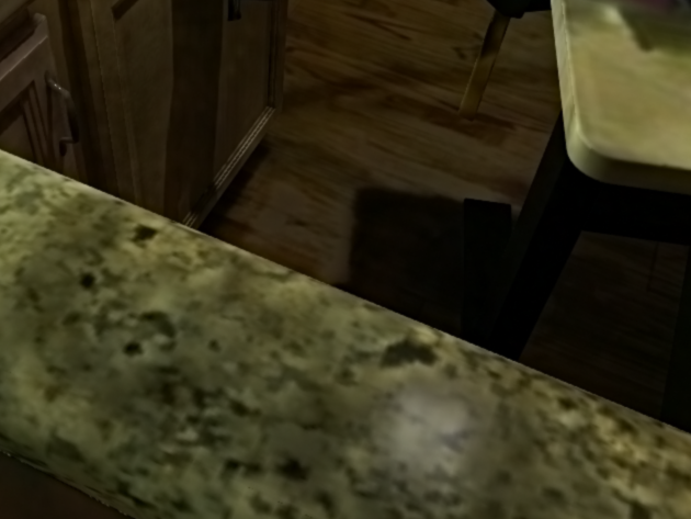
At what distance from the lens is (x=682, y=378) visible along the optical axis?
1395 millimetres

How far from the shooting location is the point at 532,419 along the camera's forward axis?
28.8cm

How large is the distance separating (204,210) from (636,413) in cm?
106.6

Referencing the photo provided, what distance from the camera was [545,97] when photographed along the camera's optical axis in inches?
69.87

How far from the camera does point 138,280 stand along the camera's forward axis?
303mm

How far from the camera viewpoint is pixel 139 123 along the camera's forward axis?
0.99m

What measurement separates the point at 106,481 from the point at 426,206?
131.6 centimetres

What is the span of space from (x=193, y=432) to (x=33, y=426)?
5.2 cm

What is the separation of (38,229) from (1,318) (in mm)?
40

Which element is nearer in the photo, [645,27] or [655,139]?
[655,139]

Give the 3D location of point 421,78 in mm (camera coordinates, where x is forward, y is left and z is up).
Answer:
(1770, -163, 388)

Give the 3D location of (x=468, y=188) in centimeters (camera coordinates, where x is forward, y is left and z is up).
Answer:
(159.4, -23.3, 13.7)

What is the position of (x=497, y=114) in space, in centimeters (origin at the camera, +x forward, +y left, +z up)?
(172.6, -31.3, 30.1)

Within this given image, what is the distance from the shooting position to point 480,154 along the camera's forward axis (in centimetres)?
165.2

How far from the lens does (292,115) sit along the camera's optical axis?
5.451 ft

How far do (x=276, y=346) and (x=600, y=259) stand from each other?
1.32 metres

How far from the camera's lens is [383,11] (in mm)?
1898

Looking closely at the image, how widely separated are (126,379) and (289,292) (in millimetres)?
65

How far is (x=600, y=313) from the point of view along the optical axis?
4.767 feet
